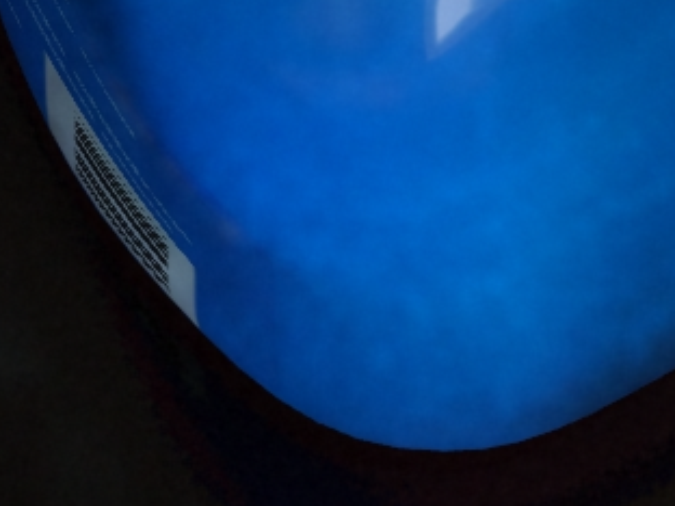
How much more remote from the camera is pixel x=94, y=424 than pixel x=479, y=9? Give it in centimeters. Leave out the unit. 13.1
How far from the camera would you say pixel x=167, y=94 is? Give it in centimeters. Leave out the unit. 52.4
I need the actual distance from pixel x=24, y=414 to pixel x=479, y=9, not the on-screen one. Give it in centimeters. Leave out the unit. 14.3
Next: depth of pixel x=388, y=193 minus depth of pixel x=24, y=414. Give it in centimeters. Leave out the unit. -11.7
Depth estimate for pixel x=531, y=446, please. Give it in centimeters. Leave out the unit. 64.6
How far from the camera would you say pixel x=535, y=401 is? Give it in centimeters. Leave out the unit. 58.3
